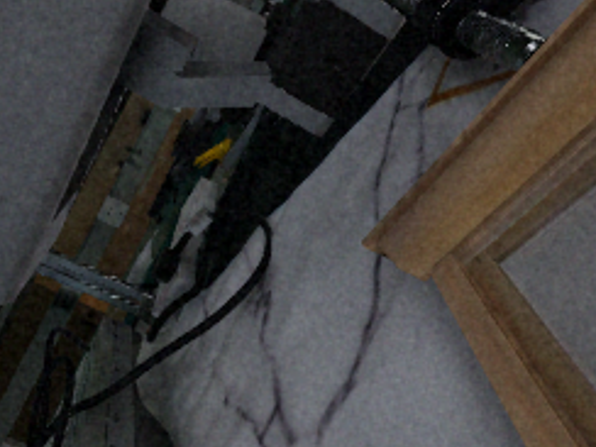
Estimate depth: point (482,401). Report lengths in cm. Just the number.
=> 13.4
How do point (15,74) and point (462,365) compare, which is closer to the camera?
=> point (15,74)
Let me know the depth of point (304,438). Report lengths in cm. Just the number.
=> 18.9
Tell me how far it is between point (462,365) and point (304,438). Report lengths in cm. Just the number.
=> 8.1
